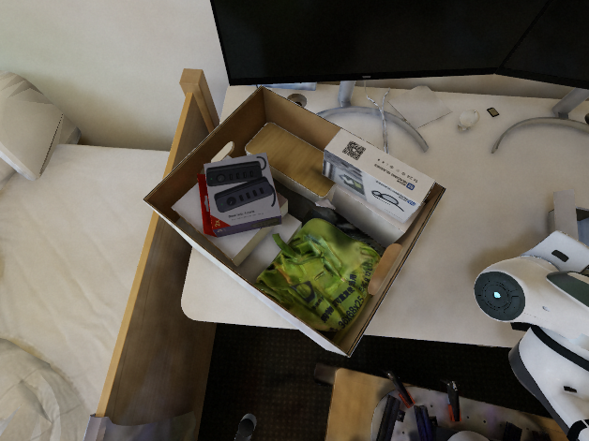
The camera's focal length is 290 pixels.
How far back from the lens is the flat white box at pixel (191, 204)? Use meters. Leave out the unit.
0.506
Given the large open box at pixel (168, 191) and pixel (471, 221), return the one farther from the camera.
pixel (471, 221)
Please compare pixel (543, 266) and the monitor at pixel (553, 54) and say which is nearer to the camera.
pixel (543, 266)
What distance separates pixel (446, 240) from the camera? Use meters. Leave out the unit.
0.717
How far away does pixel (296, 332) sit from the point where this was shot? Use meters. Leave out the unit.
1.495
